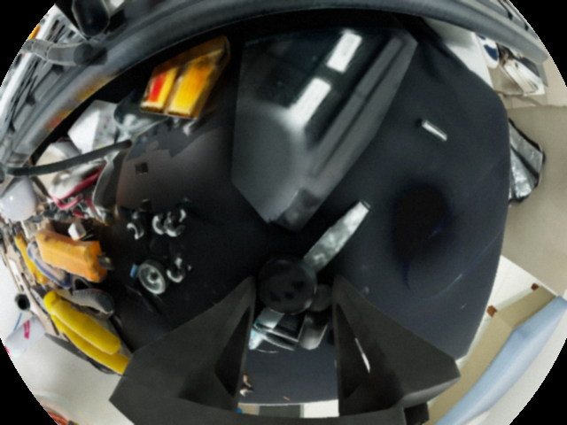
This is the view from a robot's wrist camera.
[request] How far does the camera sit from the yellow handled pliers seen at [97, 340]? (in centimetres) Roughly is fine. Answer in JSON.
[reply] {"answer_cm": 11}
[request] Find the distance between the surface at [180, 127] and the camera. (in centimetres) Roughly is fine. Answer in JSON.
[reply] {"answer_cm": 10}
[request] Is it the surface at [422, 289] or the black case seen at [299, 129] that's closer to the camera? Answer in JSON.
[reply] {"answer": "black case seen at [299, 129]"}
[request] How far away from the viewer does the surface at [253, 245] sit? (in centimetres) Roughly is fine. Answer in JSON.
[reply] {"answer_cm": 11}
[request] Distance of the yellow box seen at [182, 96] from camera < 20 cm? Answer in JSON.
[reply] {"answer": true}
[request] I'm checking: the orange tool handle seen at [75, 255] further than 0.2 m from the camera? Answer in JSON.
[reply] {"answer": false}
